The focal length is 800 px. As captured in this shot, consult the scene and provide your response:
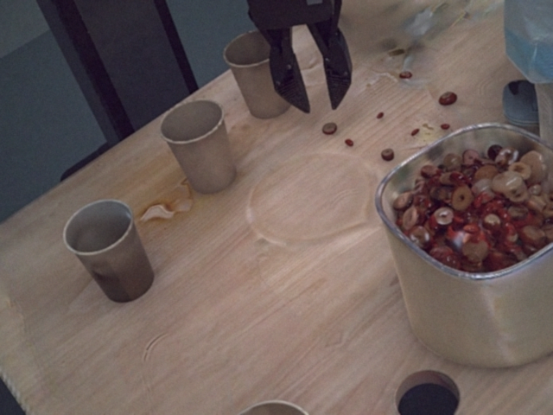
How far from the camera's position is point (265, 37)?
81.0 centimetres

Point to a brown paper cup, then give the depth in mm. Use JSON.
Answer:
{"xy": [197, 150], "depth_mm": 822}

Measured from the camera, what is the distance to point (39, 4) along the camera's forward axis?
3.595ft

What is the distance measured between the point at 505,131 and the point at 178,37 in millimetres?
646

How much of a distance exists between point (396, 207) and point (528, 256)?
10.9 cm

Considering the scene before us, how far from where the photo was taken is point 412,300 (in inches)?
25.27

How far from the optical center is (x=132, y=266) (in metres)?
0.761

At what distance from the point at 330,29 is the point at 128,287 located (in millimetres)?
321

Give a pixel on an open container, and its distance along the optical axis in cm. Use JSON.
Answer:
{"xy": [478, 144], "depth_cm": 65.8}

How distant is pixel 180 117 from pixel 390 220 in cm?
33.5

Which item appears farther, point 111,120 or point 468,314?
point 111,120

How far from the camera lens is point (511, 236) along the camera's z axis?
57.2 centimetres

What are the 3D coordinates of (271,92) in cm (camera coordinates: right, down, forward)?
(-0.5, -13.1, 91.4)

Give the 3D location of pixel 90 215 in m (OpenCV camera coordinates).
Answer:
(-0.181, 0.008, 0.782)

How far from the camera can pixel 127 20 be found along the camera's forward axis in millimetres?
1102

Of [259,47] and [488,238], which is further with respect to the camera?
[259,47]

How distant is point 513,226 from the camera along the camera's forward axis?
0.588 meters

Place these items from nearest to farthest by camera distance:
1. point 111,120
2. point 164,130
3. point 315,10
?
point 315,10, point 164,130, point 111,120

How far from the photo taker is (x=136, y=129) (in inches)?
46.95
